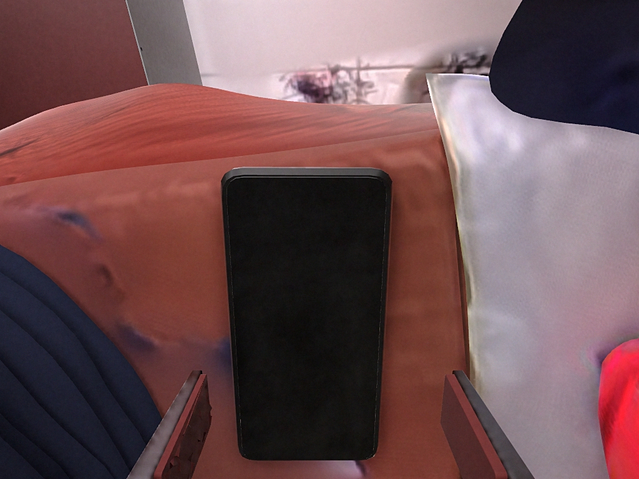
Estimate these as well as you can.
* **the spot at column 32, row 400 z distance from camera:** 15.4 cm
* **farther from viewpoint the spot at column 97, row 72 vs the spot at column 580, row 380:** The spot at column 97, row 72
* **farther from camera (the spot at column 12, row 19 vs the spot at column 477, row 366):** The spot at column 12, row 19
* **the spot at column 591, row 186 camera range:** 15.7 cm
